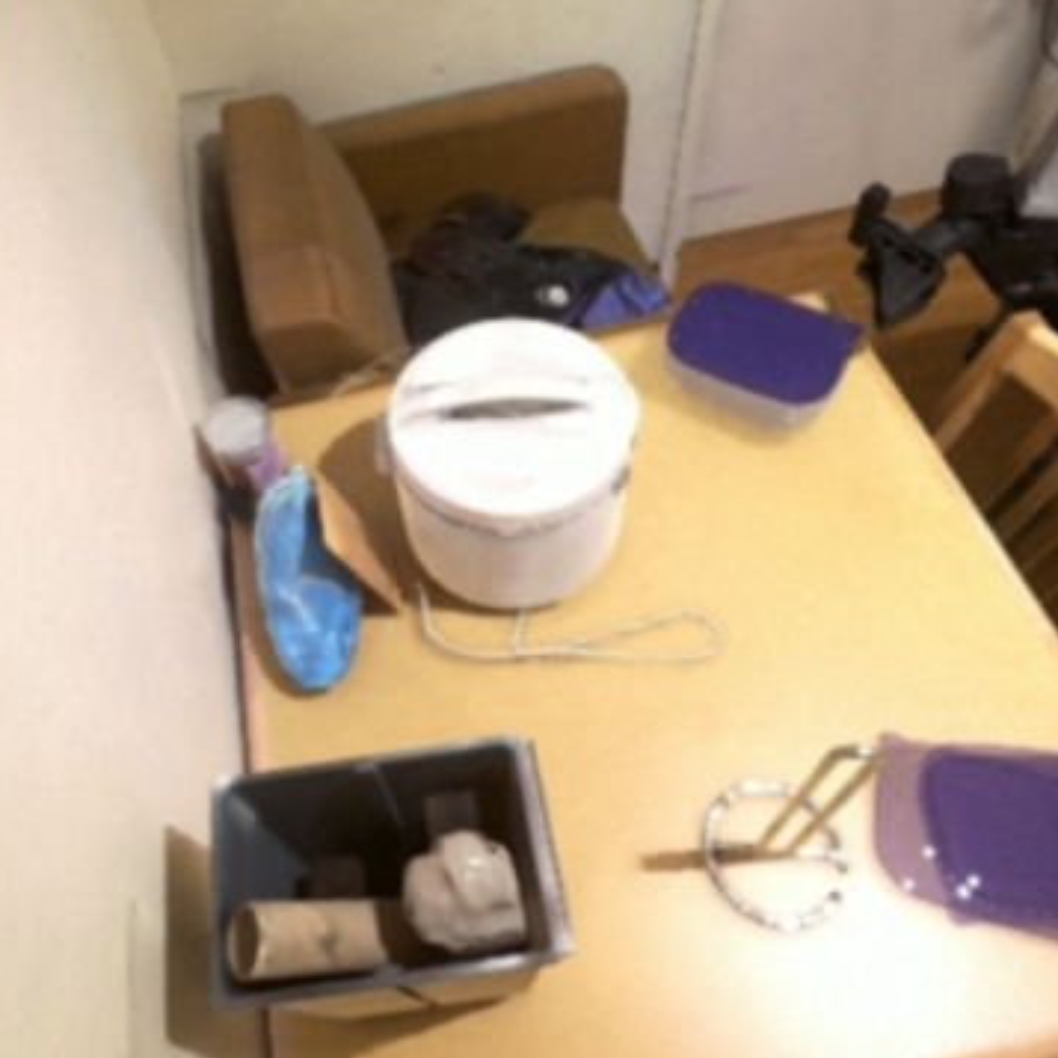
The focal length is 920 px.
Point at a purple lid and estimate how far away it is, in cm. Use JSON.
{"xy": [911, 852], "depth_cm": 89.2}
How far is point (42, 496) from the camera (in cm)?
64.1
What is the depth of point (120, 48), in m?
1.277
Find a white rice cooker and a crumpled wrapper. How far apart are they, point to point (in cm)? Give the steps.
White rice cooker: pixel (520, 514), depth ≈ 89.6 cm
Crumpled wrapper: pixel (454, 875), depth ≈ 58.4 cm
Difference across the image ≈ 22.7 cm
Depth difference = 89.6 - 58.4 = 31.2 cm
Total distance = √(difference across the image² + depth difference²) = √(22.7² + 31.2²) = 38.6 cm
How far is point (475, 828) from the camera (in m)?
0.676
